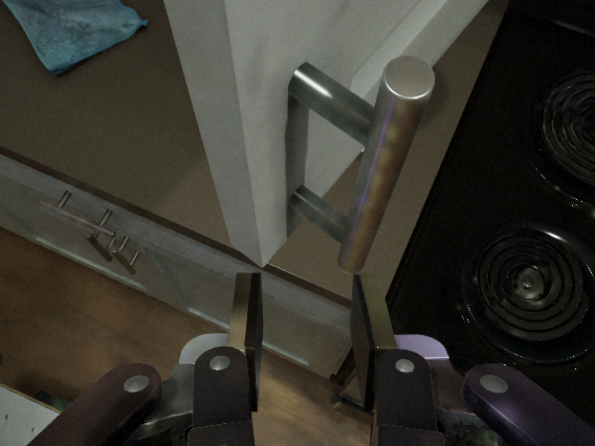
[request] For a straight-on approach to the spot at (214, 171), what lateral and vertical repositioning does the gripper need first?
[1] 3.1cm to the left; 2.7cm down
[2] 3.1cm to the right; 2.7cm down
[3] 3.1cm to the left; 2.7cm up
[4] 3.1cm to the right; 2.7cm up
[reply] [3] 3.1cm to the left; 2.7cm up
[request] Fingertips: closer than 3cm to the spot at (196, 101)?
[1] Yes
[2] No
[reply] [2] No
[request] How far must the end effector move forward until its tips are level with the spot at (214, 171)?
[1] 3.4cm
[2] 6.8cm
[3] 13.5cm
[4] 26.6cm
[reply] [1] 3.4cm
